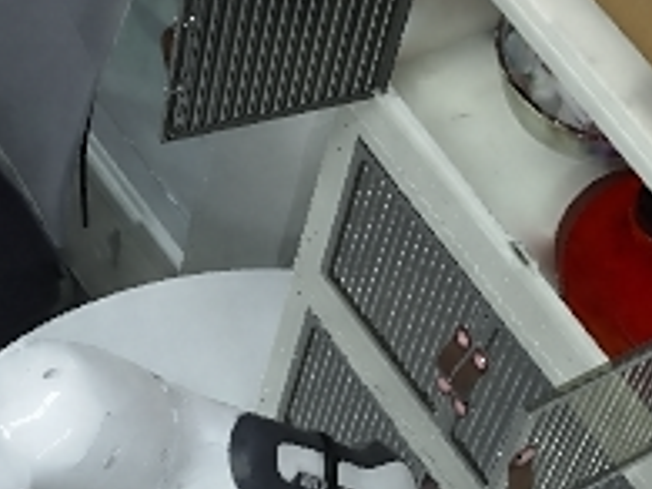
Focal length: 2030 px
Prompt: quick check: the grey office chair located at (35,8) or pixel (650,460) closer to cam?
Response: The grey office chair located at (35,8) and pixel (650,460) differ in depth, and the closer of them is pixel (650,460).

Prompt: Depth-wise, which is further back, pixel (225,383) or pixel (269,430)?
Response: Between pixel (225,383) and pixel (269,430), the more distant from the lens is pixel (225,383).

Prompt: Can you estimate how far the grey office chair located at (35,8) is from pixel (225,383)? No need to be exact.
Response: Pixel (225,383) and the grey office chair located at (35,8) are 48 centimetres apart.

Prompt: How far from the camera would you say pixel (516,48) is? No need to be exact.
Response: Pixel (516,48) appears at a camera distance of 169 centimetres.

Prompt: Find the distance between pixel (198,283) and the camera. No need to be exact.
Response: Along the camera's viewing axis, pixel (198,283) is 225 centimetres out.

Prompt: If I'm looking through this camera, how far away is pixel (45,132)? No need to be exact.
Response: The distance between the lens and pixel (45,132) is 237 centimetres.

